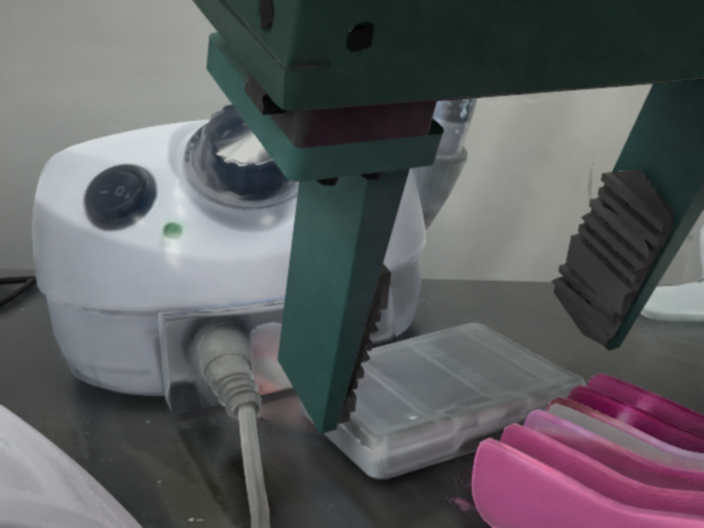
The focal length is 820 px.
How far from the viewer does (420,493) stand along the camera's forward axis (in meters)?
0.184

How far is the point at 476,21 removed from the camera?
0.115 meters

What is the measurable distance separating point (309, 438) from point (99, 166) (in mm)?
104

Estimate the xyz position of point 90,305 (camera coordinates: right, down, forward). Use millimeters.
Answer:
(-76, 12, 240)

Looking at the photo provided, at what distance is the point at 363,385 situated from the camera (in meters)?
0.215

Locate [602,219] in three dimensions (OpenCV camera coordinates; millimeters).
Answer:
(67, -12, 218)

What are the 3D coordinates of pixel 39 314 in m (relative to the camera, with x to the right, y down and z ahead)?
(-0.141, 0.022, 0.368)

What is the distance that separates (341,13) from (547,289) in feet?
0.798

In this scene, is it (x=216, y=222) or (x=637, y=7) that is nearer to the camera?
(x=637, y=7)

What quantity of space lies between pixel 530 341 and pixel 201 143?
12.5 centimetres

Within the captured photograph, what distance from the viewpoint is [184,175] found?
0.241 metres

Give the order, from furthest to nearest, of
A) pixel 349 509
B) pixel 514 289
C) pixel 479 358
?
pixel 514 289 > pixel 479 358 > pixel 349 509

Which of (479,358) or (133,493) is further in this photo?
(479,358)

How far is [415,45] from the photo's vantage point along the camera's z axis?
112 mm

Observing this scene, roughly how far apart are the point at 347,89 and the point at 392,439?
9.9 cm

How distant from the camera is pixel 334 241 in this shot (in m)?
0.156

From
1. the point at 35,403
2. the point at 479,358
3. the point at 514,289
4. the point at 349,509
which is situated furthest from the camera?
the point at 514,289

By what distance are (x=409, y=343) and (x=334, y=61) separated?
14.4 cm

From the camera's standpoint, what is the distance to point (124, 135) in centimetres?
26.8

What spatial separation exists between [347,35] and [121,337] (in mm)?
162

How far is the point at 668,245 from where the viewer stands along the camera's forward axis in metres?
0.203

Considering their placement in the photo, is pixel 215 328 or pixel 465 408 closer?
pixel 465 408

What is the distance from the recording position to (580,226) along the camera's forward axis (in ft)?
0.730
